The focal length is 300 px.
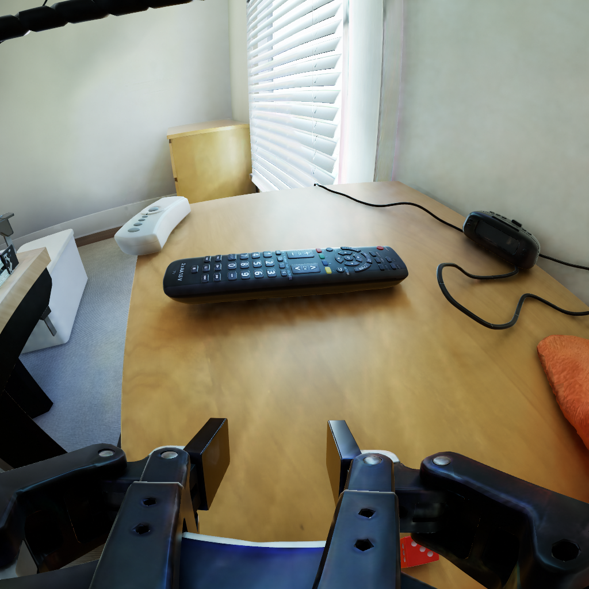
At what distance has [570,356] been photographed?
16.5 cm

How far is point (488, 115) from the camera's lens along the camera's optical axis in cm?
33.4

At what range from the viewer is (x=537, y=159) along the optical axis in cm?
28.6

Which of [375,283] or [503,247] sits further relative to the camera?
[503,247]

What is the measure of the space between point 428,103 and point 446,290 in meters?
0.429

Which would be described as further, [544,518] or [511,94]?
[511,94]

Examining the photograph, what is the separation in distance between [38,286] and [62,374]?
93.1cm

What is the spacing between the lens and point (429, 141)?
471 mm

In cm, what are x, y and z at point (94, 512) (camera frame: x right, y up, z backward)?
(-6.0, -6.6, -6.0)

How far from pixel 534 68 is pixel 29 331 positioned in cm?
86.0

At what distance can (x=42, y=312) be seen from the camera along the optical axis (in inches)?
16.42

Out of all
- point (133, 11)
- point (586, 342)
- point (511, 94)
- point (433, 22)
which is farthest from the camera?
point (433, 22)

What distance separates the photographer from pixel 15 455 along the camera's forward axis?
0.878ft

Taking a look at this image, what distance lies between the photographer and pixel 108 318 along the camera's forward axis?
135.0cm

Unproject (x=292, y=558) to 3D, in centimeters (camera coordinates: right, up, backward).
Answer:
(0.0, -4.5, -3.8)

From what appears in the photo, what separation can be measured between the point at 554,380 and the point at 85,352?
5.078 feet

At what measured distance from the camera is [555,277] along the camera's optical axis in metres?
0.306

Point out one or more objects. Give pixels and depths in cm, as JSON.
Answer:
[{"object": "black cable", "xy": [443, 222], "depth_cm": 39.1}, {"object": "white controller", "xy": [160, 218], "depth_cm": 33.2}, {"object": "black remote control", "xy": [203, 286], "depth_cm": 22.8}]
